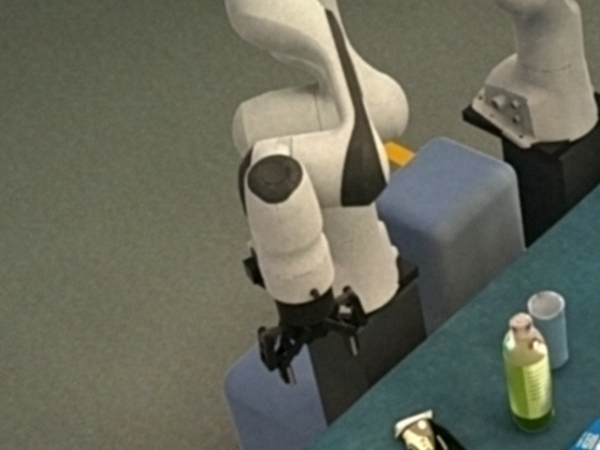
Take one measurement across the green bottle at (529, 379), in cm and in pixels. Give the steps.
Physical span ~ 6.1 cm
Edge pixels: (507, 383), (550, 376)
Span in the image = sqrt((550 - 507)**2 + (383 - 376)**2) = 44 px
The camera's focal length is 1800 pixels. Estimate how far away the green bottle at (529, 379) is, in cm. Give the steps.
Distance from the camera = focal length * physical span / span in the image = 1800 * 6.1 / 44 = 249.5 cm
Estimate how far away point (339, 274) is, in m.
2.76
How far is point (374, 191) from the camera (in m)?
2.23
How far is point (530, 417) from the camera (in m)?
2.58
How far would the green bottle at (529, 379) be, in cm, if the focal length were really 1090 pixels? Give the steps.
Distance from the camera = focal length * physical span / span in the image = 1090 * 6.1 / 44 = 151.1 cm
